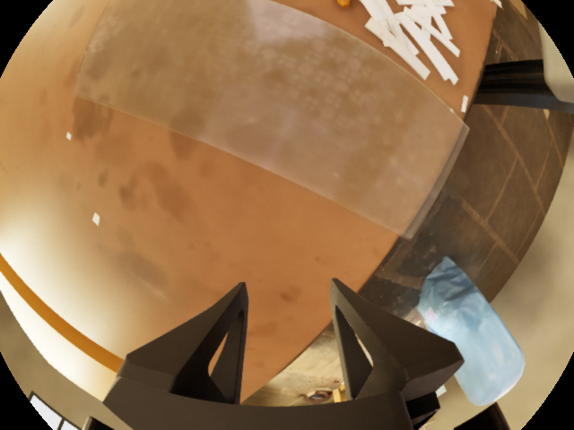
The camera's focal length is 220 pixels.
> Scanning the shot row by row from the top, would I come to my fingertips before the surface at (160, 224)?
no
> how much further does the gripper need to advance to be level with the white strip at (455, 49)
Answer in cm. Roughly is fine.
13 cm
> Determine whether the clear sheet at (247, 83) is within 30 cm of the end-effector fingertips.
yes
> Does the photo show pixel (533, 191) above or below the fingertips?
above
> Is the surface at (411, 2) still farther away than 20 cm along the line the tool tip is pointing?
no
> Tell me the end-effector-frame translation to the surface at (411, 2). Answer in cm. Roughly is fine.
right by 14 cm, up by 25 cm, forward by 12 cm
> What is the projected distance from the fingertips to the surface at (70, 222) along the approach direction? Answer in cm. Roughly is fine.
13 cm
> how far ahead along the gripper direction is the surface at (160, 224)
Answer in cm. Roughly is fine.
13 cm
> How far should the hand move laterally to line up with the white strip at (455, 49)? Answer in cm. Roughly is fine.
right by 20 cm
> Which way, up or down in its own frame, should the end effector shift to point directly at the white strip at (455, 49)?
up
